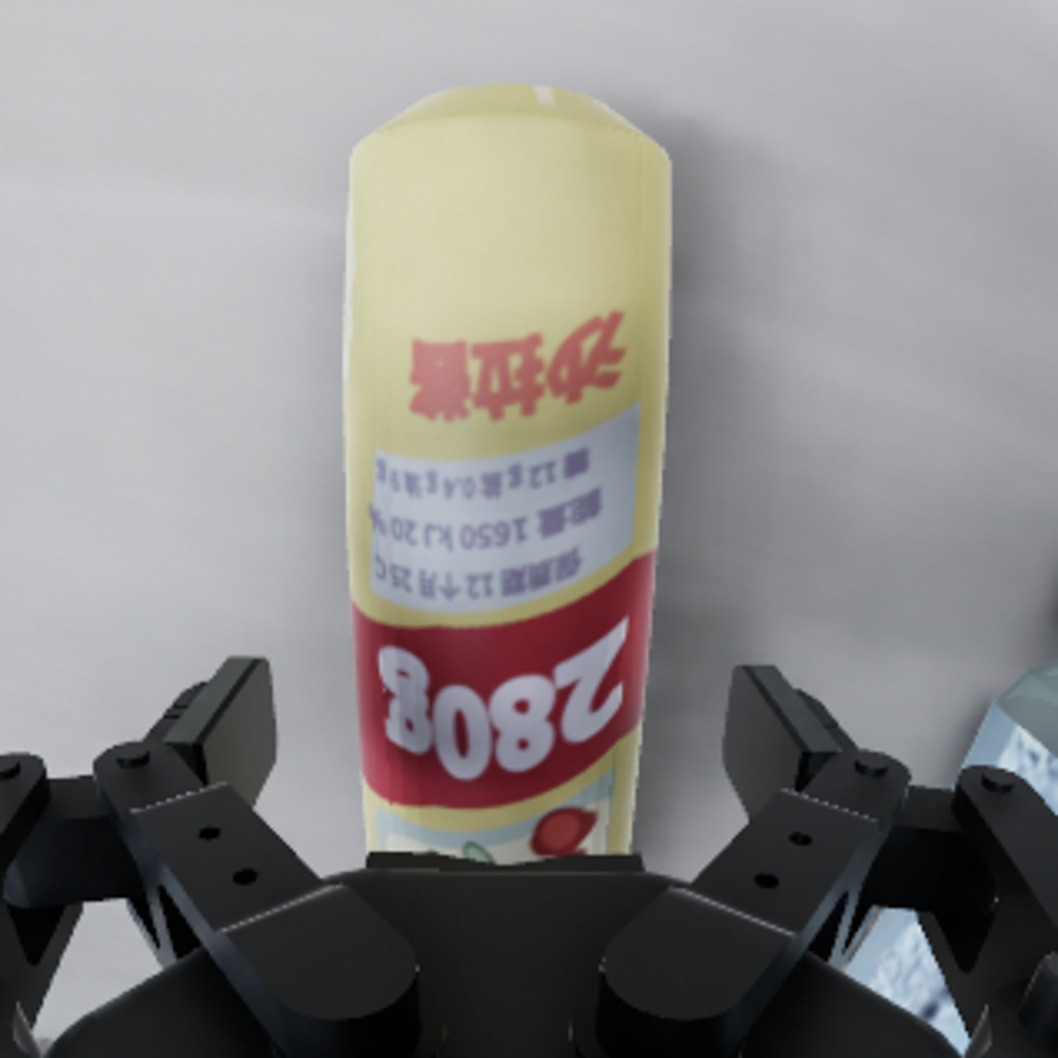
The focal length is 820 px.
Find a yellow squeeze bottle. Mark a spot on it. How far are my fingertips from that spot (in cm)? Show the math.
Where the fingertips would meet: pixel (501, 696), depth ~ 15.4 cm
Yellow squeeze bottle: pixel (467, 331), depth ~ 11.3 cm
Ahead = object depth - fingertip depth = 11.3 - 15.4 = -4.1 cm
Right of the fingertips ~ -0.4 cm
Down from the fingertips ~ -5.6 cm
Total distance = sqrt(ahead**2 + right**2 + down**2) = sqrt((-4.1)**2 + (-0.4)**2 + (-5.6)**2) = 7.0 cm
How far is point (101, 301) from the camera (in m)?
0.159
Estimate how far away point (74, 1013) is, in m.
0.231
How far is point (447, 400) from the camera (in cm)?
11.7
